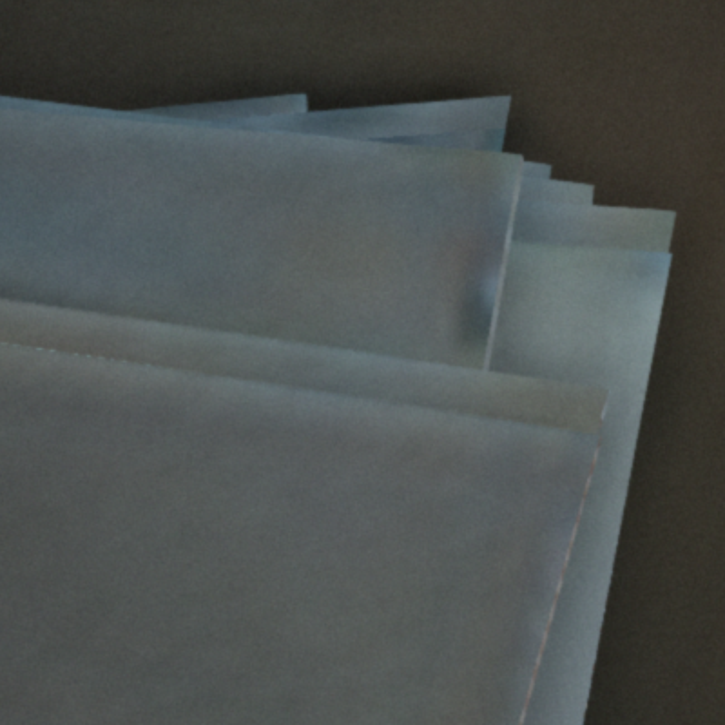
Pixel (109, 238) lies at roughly 14.8cm from the camera.
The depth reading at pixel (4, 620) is 14.1cm.
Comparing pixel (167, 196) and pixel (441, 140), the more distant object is pixel (441, 140).
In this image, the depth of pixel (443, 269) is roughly 13.8cm.
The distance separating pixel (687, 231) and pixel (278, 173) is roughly 8.2cm.
